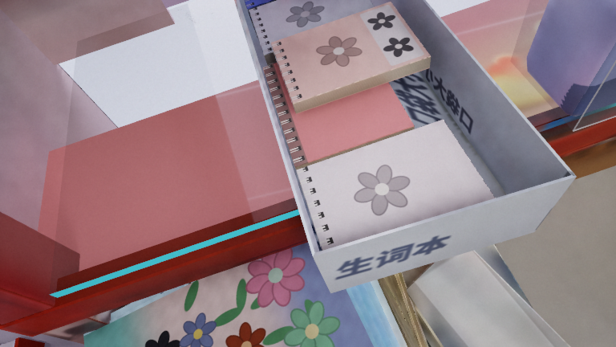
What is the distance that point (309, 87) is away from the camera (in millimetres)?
263

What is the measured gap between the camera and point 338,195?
0.226m

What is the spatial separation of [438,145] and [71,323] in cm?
30.3

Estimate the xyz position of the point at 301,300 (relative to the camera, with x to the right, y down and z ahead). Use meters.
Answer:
(-0.005, 0.100, 0.303)

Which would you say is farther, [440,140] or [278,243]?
[278,243]

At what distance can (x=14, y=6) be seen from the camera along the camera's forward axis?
0.393 metres

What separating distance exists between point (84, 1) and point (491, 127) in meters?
0.417

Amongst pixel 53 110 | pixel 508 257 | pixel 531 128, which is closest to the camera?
pixel 531 128

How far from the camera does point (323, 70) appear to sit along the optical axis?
0.882ft

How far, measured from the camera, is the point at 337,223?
216 mm

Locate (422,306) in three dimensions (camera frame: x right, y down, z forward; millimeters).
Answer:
(108, 125, 364)

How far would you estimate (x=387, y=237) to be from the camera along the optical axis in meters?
0.181

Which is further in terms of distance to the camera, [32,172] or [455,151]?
[32,172]

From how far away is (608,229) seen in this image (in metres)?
0.493

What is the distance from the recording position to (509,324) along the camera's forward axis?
1.123ft

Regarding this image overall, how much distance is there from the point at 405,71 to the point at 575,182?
0.416m

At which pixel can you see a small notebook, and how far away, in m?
(303, 130), 0.257 m

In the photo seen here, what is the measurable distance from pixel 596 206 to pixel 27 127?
0.674m
